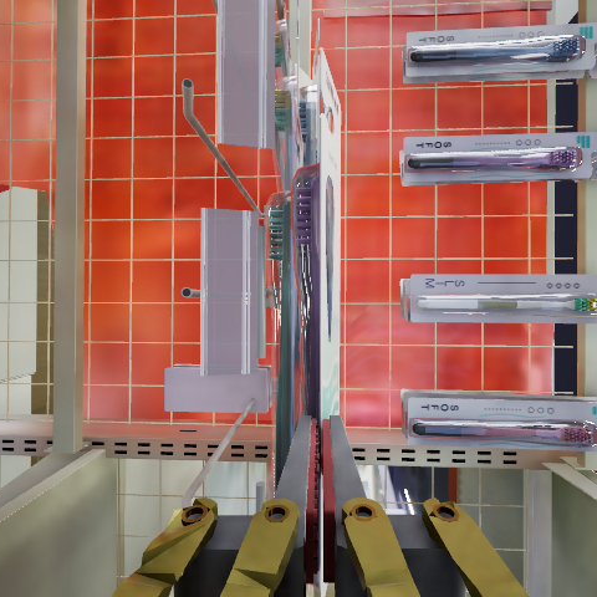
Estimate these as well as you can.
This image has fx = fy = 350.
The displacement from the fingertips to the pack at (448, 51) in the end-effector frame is 14.4 cm right, 31.3 cm up and 28.0 cm forward.
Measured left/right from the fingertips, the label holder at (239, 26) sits 3.6 cm left.
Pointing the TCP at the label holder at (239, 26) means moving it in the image up.
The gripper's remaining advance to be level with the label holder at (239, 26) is 2.8 cm.
